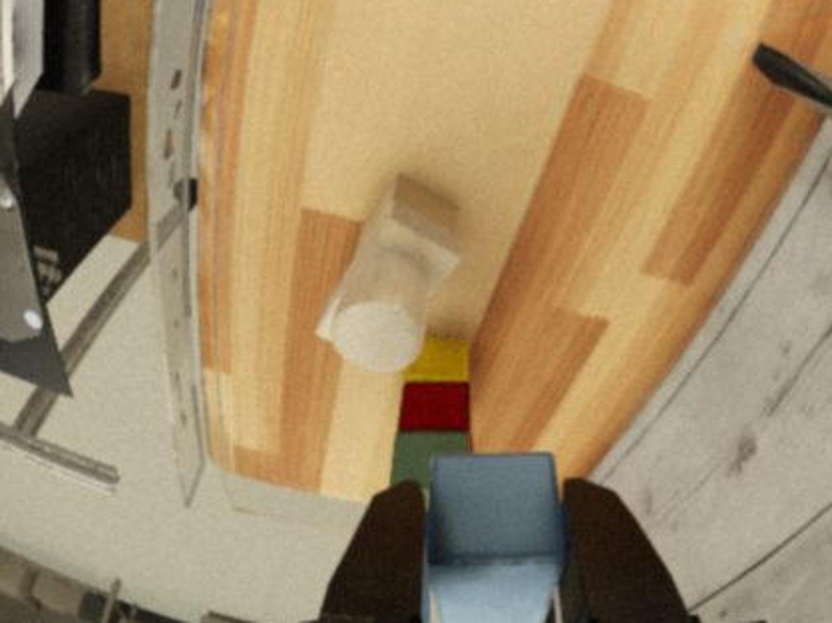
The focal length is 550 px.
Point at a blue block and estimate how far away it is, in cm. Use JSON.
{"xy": [522, 556], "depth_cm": 9.9}
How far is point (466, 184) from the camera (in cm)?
21.4
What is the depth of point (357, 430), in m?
0.30
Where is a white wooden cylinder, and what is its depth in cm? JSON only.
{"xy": [359, 331], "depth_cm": 15.8}
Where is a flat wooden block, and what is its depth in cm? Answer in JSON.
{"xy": [430, 249], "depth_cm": 17.8}
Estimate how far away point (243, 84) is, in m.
0.19
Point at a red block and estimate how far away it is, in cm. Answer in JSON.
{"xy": [452, 403], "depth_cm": 22.6}
